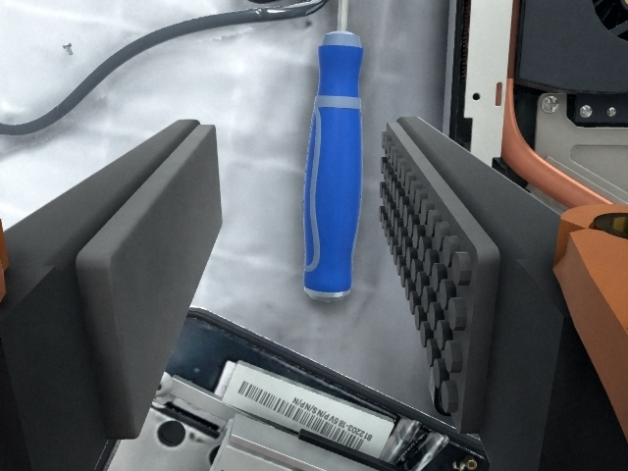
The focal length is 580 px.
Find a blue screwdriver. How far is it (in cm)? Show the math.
Location: (330, 279)
Opposite edges: (307, 149), (363, 152)
Apparent size = √((363 - 307)² + (152 - 149)²) = 56 px
Physical size ≈ 2.0 cm
Depth = focal length × physical size / apparent size = 580 × 2.0 / 56 = 20.7 cm
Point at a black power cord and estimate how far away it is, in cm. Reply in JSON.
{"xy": [129, 49], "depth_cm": 20.2}
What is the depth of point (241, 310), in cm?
23.8
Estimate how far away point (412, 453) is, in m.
0.179
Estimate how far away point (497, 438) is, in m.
0.052
